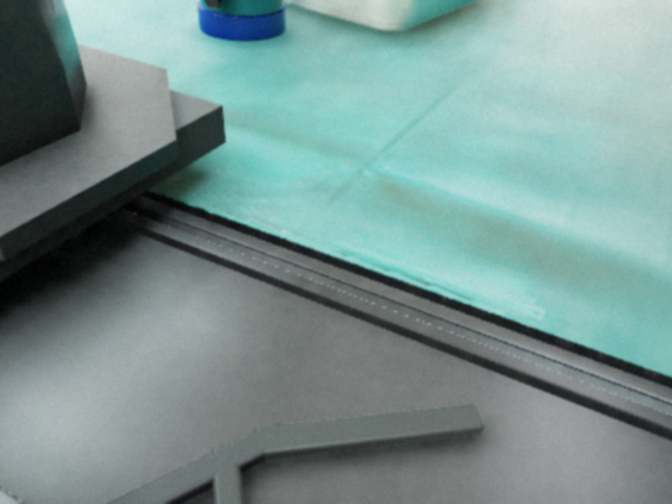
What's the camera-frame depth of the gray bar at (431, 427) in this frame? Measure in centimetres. 17.9 cm
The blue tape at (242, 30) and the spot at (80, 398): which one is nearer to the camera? the spot at (80, 398)
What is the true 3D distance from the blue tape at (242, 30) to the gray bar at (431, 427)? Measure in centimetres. 38.7 cm
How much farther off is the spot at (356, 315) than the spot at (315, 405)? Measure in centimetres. 3.4 cm
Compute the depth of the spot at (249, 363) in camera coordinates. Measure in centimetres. 20.7 cm
